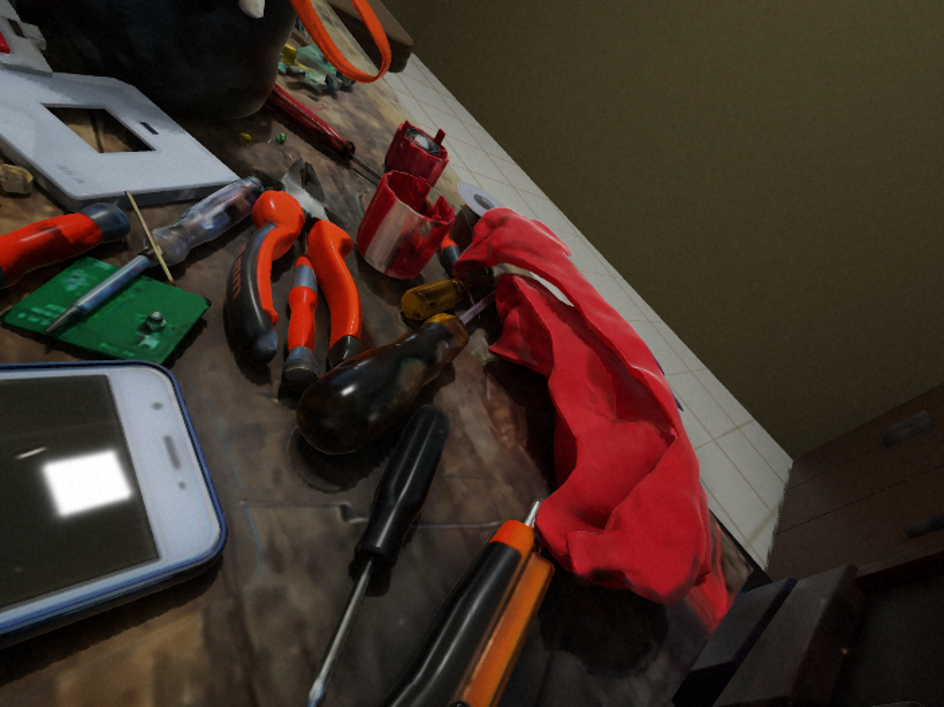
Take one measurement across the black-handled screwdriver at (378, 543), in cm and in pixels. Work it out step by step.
Real span ≈ 11.9 cm
Opposite edges: (305, 705), (440, 407)
Span in the image = √((440 − 305)² + (705 − 407)²) = 327 px
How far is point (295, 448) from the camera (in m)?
0.178
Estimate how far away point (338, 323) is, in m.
0.219
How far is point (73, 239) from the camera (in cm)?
16.7
